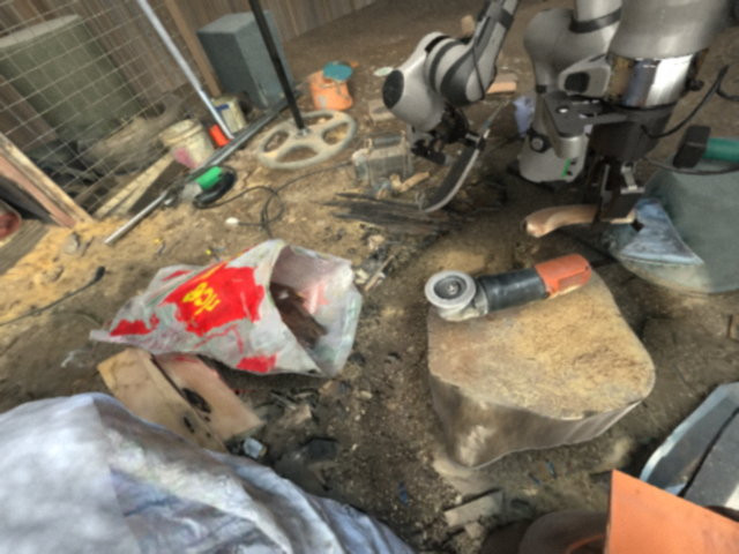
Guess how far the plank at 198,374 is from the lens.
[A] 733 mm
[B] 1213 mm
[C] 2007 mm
A
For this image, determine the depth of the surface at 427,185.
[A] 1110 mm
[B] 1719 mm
A
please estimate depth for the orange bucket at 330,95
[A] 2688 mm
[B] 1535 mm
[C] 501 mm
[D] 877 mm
B
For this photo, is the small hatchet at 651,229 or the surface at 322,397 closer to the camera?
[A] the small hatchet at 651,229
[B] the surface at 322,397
A
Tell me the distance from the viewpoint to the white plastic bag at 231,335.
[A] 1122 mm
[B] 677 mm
B
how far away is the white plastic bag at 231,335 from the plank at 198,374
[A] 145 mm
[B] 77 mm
A
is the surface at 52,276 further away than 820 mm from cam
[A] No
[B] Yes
B
